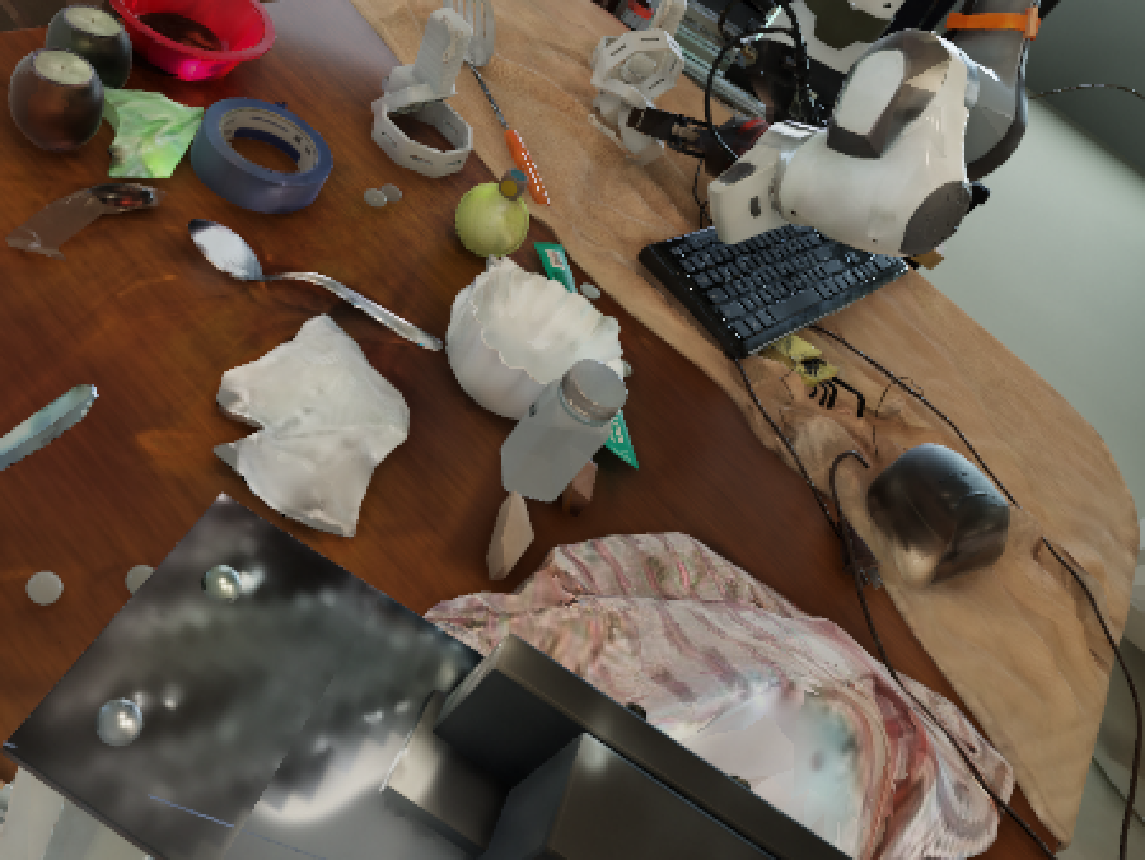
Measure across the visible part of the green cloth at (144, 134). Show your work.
True span ≈ 6.0 cm
Edge pixels: (114, 132), (193, 138)
Span in pixels = √((193 − 114)² + (138 − 132)²) = 79 px
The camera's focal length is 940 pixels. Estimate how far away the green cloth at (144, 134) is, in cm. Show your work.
Depth = focal length × true span ÷ span in pixels = 940 × 6.0 ÷ 79 = 71.4 cm
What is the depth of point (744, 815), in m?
0.214
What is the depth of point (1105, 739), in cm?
198.8
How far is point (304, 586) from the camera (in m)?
0.257
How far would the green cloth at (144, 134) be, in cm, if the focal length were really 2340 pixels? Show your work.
Depth = focal length × true span ÷ span in pixels = 2340 × 6.0 ÷ 79 = 177.7 cm
